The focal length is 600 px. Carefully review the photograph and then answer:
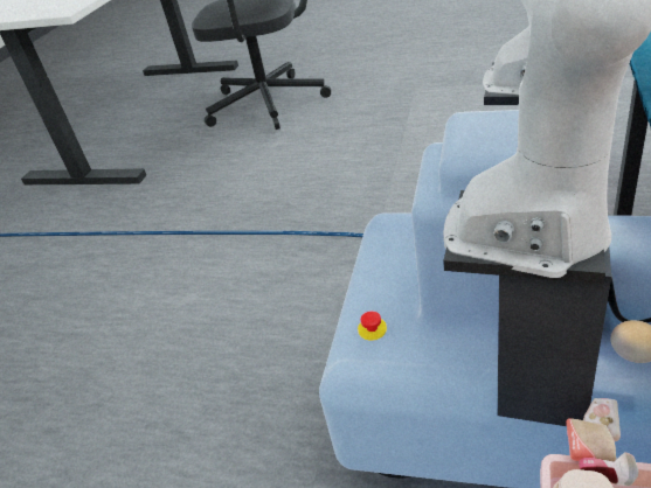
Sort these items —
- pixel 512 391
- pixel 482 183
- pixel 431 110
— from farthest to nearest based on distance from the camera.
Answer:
pixel 431 110, pixel 512 391, pixel 482 183

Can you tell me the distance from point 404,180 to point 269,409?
3.578ft

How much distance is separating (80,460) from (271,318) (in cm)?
62.3

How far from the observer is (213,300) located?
1.92 metres

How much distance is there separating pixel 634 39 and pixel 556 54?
68 millimetres

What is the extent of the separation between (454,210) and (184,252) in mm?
1447

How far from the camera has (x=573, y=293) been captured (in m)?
0.79

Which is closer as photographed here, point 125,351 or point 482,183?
point 482,183

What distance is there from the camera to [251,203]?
2.33 m

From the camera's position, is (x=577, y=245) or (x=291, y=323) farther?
(x=291, y=323)

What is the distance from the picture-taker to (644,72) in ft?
3.84

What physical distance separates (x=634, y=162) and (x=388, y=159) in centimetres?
103.3

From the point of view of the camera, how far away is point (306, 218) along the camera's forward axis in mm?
2191

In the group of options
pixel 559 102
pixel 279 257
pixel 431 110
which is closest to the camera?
pixel 559 102

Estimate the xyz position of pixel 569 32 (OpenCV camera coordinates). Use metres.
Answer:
(0.223, -0.194, 0.535)

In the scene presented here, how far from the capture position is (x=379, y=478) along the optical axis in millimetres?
1351

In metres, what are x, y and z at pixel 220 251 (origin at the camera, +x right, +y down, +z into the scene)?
(-0.371, 0.026, 2.121)

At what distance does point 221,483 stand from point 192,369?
0.38m

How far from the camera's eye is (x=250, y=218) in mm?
2251

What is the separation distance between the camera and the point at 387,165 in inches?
94.20

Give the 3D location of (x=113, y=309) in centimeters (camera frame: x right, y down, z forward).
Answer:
(-68.6, 21.4, 196.6)

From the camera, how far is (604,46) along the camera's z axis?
1.748ft
